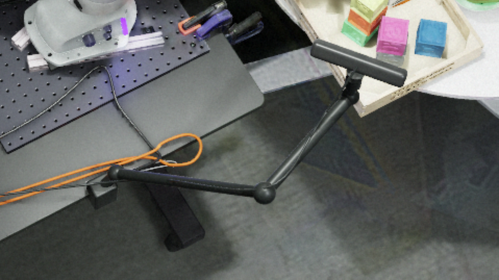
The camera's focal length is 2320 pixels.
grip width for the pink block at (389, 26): 0.06 m
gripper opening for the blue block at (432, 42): 0.06 m
